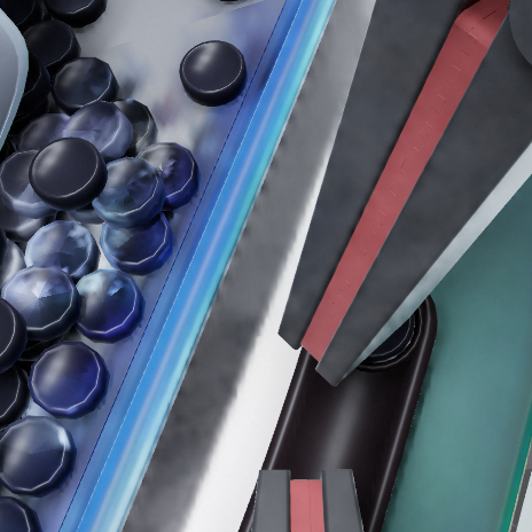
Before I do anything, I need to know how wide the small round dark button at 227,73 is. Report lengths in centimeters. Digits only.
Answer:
1.6
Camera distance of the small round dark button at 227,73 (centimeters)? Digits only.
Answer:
18.9
